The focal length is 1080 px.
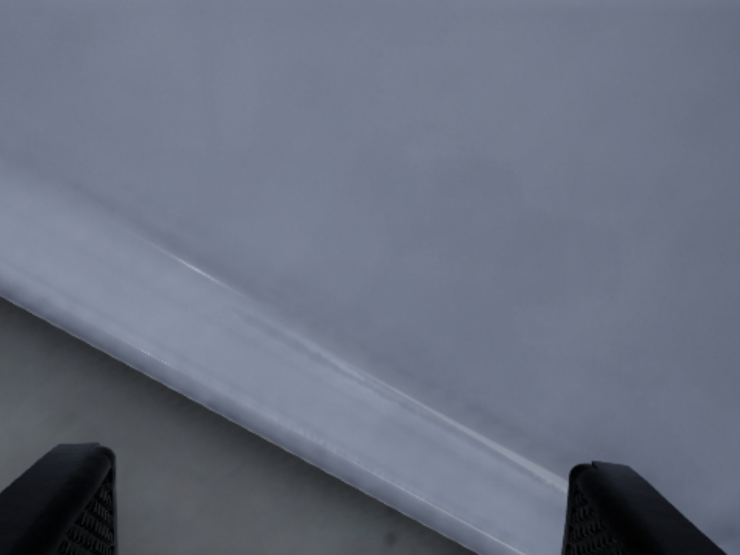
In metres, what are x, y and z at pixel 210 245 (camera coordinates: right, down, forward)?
(-0.025, -0.005, 0.166)

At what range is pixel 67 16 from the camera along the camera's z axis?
0.514 ft

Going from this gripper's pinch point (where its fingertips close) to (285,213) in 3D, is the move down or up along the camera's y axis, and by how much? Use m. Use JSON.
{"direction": "up", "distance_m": 0.038}

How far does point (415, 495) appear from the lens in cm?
16.2

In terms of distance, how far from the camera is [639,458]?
178 millimetres

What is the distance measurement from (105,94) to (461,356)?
68 millimetres

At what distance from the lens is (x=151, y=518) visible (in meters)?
0.183

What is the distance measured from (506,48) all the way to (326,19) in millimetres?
27

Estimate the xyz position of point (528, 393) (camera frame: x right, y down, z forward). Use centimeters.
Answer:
(2.5, 1.9, 17.4)

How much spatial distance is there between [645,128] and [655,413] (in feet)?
0.151

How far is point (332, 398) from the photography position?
0.166 m

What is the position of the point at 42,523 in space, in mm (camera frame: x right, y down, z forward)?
(-30, 22, 98)

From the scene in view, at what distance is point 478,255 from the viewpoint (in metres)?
0.168

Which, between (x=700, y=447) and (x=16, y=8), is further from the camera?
(x=700, y=447)

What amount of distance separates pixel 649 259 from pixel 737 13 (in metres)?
0.038

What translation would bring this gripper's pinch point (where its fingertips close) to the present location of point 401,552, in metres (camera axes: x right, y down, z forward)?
(0.009, 0.019, 0.063)

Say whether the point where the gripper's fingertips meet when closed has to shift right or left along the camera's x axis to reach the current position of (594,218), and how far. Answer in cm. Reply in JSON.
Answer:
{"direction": "right", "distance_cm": 3.8}

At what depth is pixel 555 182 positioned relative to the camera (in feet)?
0.544

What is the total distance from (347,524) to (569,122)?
0.250 ft

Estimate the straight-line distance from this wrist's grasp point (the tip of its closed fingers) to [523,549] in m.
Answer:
0.051

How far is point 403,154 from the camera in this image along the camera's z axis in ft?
0.538

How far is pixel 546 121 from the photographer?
16.4 cm
